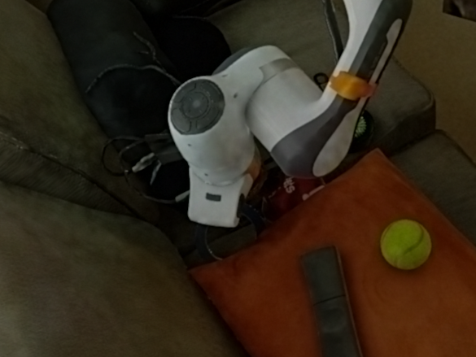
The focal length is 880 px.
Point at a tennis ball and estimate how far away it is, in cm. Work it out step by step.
Position in the image: (400, 242)
Edges: (388, 226), (423, 262)
Apparent span = √((423 − 388)² + (262 − 226)²) = 50 px
True span ≈ 6.3 cm
Distance = focal length × true span ÷ apparent span = 880 × 6.3 ÷ 50 = 110.9 cm
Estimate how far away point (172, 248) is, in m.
1.304
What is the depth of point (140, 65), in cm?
131.2
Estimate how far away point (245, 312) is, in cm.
117.2
